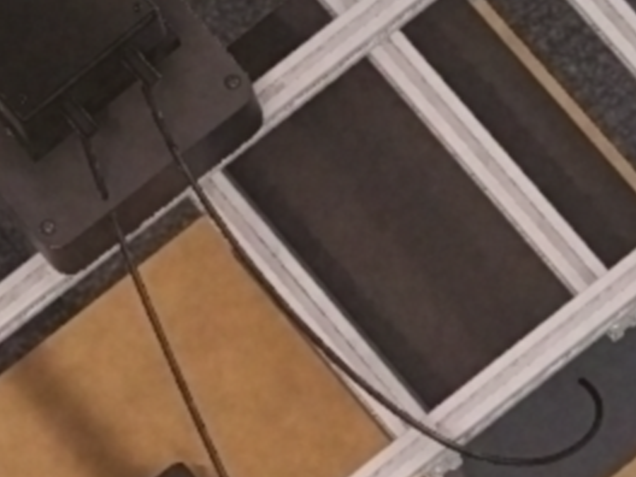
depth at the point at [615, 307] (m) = 3.09
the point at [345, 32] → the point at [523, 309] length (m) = 0.17
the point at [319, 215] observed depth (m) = 3.21
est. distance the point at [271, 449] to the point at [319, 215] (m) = 0.28
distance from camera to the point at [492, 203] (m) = 3.20
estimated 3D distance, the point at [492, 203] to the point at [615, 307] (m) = 0.14
